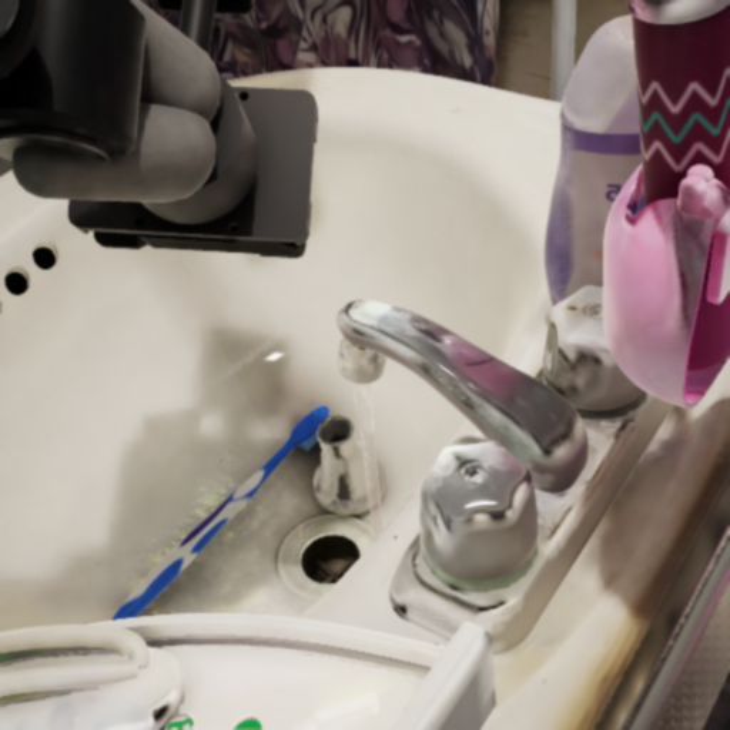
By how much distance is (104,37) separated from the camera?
16.03 inches

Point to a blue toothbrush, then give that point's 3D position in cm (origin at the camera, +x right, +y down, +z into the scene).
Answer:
[207,529], at (-8.8, 9.2, 68.6)

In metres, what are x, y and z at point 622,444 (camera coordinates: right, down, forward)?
(0.109, 0.033, 0.520)

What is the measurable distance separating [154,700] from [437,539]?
17.3cm

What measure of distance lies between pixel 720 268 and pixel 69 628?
0.213 meters

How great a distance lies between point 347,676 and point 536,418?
197 millimetres

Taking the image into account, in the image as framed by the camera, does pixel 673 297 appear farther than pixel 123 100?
No

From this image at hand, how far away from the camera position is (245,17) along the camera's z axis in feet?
6.876

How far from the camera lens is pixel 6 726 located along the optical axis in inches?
12.52

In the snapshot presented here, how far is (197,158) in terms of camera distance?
1.496ft

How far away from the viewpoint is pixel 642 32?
0.347 meters

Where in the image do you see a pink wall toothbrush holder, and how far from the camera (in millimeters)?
(645, 275), 375 millimeters

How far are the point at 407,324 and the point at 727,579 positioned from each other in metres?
0.190

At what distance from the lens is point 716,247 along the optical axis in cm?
36.0

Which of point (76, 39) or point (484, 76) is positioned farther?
point (484, 76)

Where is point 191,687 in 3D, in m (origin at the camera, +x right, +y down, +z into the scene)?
(-0.046, 0.086, 0.326)

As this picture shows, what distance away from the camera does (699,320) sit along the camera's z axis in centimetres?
40.5

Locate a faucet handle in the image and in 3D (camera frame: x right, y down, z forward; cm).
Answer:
[478,501], at (4.2, 5.0, 45.4)

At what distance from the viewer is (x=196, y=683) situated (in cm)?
32.7

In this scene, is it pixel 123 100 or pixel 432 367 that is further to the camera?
pixel 432 367
